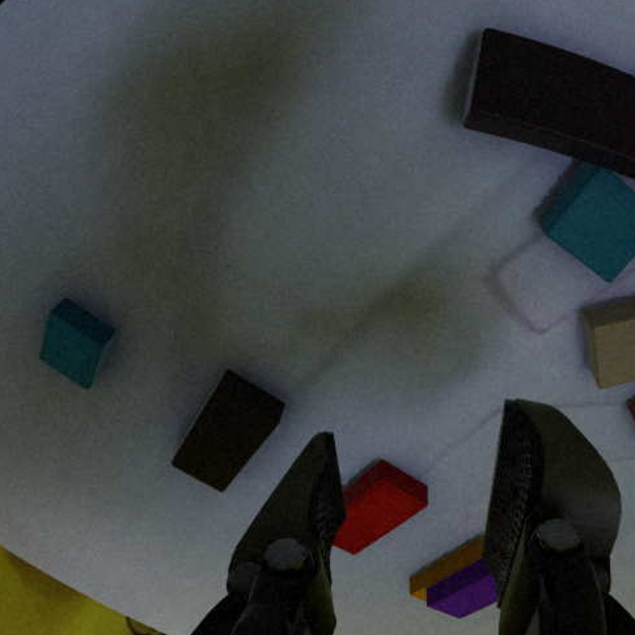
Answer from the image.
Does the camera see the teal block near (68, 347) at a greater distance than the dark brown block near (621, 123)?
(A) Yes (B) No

(A) Yes

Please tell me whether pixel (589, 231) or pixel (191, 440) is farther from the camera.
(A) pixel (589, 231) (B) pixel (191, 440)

(B) pixel (191, 440)

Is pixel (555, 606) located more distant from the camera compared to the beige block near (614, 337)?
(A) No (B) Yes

(A) No

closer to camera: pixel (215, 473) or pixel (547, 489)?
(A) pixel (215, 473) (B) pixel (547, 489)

(B) pixel (547, 489)

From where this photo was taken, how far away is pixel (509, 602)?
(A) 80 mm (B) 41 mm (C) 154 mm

(A) 80 mm

